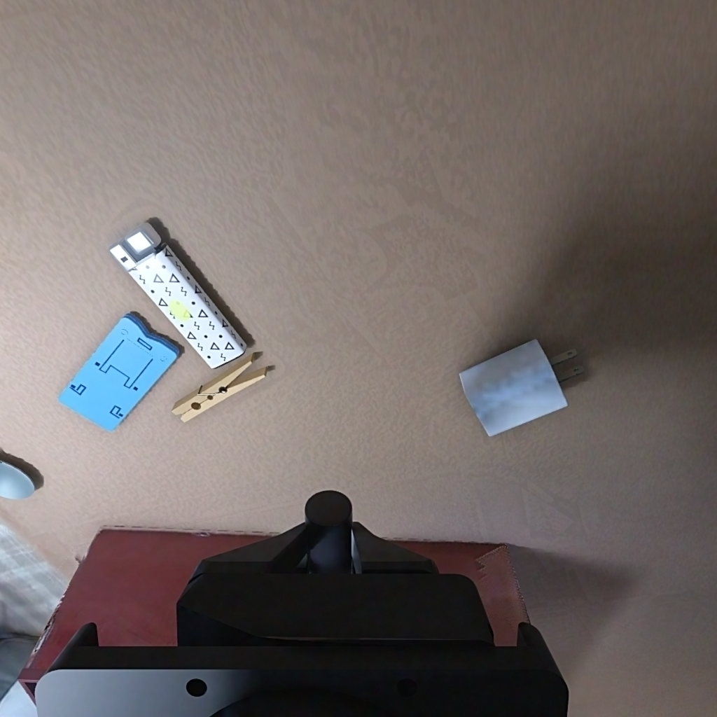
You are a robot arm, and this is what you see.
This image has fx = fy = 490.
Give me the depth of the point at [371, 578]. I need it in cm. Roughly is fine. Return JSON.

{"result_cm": 12}

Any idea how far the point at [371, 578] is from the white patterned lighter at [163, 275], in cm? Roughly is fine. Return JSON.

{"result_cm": 19}

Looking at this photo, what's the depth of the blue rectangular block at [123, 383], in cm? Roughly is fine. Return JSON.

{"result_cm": 29}

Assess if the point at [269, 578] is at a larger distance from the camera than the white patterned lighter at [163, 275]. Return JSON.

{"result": false}

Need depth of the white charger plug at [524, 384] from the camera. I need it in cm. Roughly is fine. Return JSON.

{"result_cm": 26}

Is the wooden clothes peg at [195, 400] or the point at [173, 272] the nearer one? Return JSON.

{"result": "point at [173, 272]"}

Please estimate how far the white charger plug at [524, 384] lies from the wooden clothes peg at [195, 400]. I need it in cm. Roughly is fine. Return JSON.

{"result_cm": 19}

